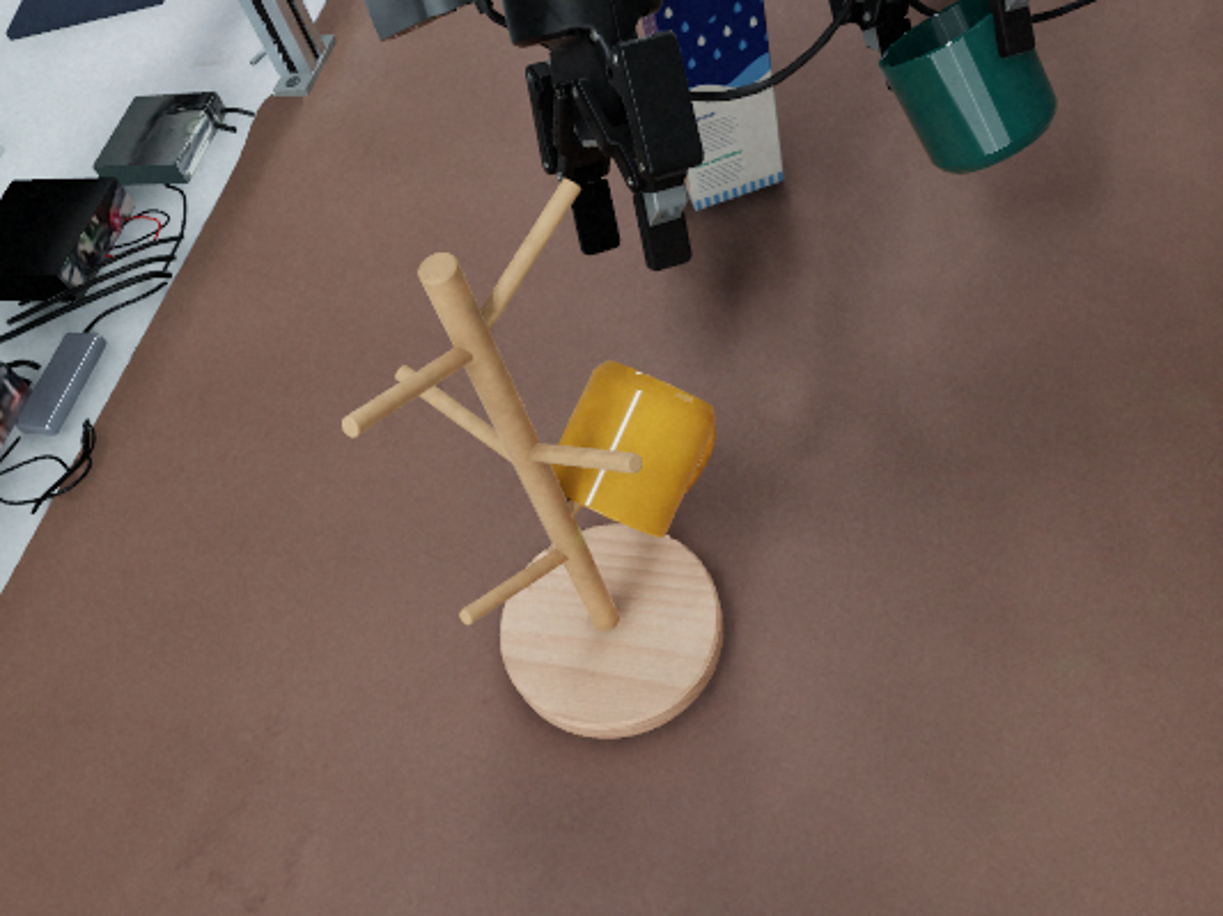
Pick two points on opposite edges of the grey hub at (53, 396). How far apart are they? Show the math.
Physical span ≈ 10.3 cm
Endpoints: (33, 433), (90, 333)
Apparent span = √((90 − 33)² + (433 − 333)²) = 115 px
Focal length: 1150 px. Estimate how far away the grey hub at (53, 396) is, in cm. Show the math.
Depth = focal length × physical span / apparent span = 1150 × 10.3 / 115 = 103.0 cm
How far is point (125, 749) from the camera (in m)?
0.768
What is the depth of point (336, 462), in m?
0.852
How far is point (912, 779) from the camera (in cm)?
61.2
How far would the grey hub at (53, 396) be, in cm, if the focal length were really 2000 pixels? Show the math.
Depth = focal length × physical span / apparent span = 2000 × 10.3 / 115 = 179.1 cm
